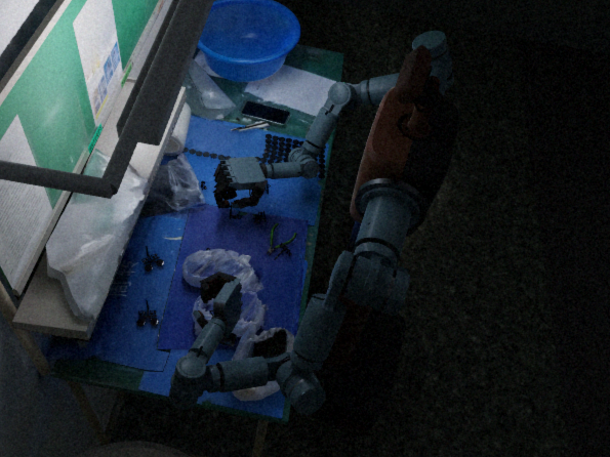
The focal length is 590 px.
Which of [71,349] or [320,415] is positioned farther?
[320,415]

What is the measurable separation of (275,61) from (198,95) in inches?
12.04

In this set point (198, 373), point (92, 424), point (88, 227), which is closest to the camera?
point (198, 373)

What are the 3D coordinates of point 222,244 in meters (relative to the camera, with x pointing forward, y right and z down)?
(1.793, -0.248, 0.048)

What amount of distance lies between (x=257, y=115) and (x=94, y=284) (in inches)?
41.15

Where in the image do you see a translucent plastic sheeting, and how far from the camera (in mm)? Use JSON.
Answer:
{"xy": [85, 231], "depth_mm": 1314}

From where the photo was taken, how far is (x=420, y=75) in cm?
126.7

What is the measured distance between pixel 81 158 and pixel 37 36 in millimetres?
375

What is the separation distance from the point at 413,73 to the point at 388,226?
327 mm

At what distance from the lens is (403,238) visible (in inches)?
51.08

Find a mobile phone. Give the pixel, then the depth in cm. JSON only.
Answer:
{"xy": [253, 109], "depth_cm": 214.0}

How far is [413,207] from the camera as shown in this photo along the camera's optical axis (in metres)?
1.331

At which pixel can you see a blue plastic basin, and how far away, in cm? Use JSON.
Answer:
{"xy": [234, 45], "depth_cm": 234.5}

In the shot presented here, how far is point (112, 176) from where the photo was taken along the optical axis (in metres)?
0.866

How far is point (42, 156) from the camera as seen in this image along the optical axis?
4.038 feet

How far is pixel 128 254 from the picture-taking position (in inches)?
68.26

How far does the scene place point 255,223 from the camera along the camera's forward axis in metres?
1.853

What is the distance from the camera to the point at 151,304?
164.9 centimetres

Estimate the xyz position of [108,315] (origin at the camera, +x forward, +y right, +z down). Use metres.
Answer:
(1.615, -0.536, 0.236)

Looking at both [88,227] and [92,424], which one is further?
[92,424]
